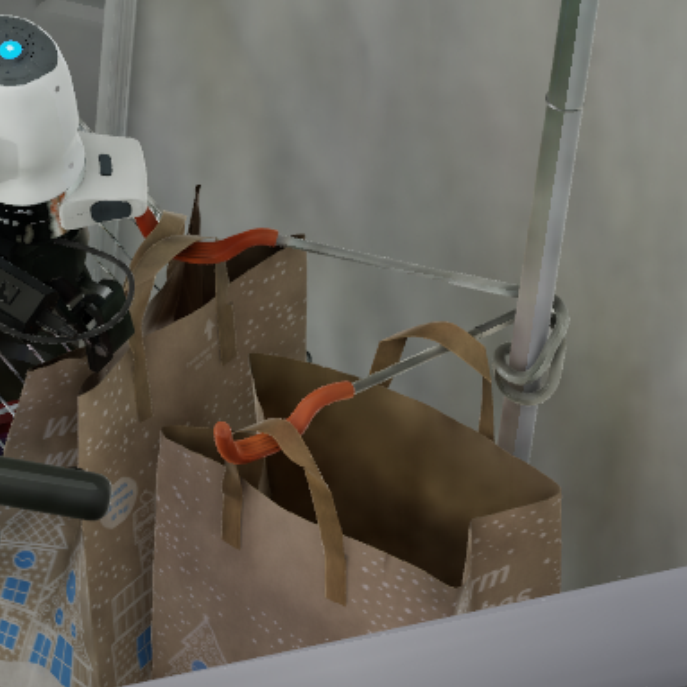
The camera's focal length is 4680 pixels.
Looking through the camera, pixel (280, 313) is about 3.91 m away.
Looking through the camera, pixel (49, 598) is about 3.91 m away.
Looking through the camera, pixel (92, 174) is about 3.52 m away.
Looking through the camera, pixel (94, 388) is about 3.72 m away.
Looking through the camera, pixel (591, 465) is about 4.08 m away.
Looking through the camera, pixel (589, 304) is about 4.02 m away.
